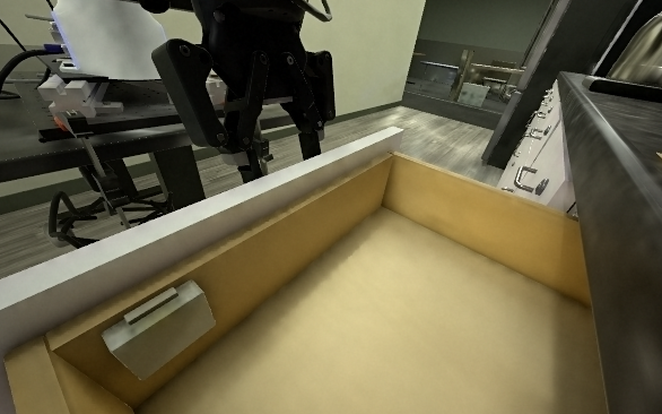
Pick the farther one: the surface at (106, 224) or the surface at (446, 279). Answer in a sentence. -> Of the surface at (106, 224) and the surface at (446, 279), the camera is farther from the surface at (106, 224).
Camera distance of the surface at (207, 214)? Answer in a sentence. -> In this image, the depth of the surface at (207, 214) is roughly 147 mm.
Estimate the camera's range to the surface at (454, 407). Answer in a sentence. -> The distance from the camera to the surface at (454, 407) comes out to 156 mm.
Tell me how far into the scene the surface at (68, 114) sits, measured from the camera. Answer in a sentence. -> The photo places the surface at (68, 114) at a depth of 311 mm.
